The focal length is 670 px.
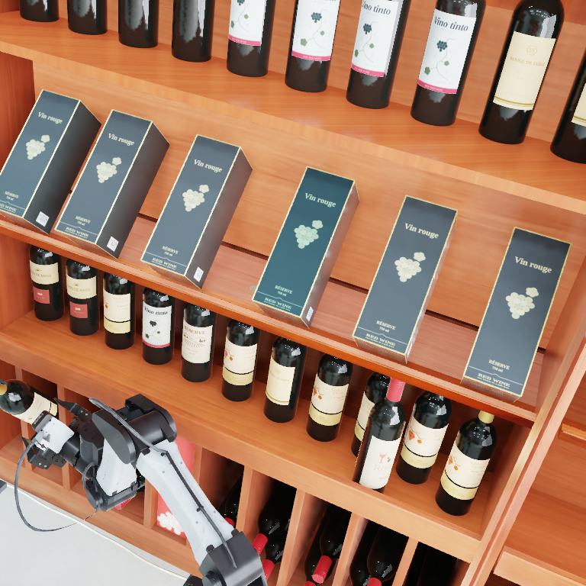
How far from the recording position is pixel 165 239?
1.232 meters

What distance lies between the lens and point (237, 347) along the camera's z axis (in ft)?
4.739

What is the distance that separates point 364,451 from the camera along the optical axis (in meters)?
1.292

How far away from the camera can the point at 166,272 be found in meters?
1.258

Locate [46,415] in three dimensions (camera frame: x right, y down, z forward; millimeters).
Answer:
(-484, 240, 1313)

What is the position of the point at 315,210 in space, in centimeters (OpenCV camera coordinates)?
(4.0, -14.7, 119.2)

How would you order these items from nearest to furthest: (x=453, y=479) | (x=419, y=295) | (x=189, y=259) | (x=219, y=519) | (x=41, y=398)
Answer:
(x=219, y=519) < (x=419, y=295) < (x=189, y=259) < (x=453, y=479) < (x=41, y=398)

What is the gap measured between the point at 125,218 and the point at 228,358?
0.377 metres

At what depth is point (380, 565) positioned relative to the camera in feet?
4.719

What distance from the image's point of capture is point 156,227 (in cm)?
124.2

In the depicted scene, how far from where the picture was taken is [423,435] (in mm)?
1319

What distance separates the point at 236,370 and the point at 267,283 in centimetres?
36.6

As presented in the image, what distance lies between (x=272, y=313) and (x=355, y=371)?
0.329 metres

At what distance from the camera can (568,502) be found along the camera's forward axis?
141.0 centimetres

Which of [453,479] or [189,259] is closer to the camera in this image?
[189,259]

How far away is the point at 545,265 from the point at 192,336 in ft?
2.514

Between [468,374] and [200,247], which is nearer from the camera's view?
[468,374]
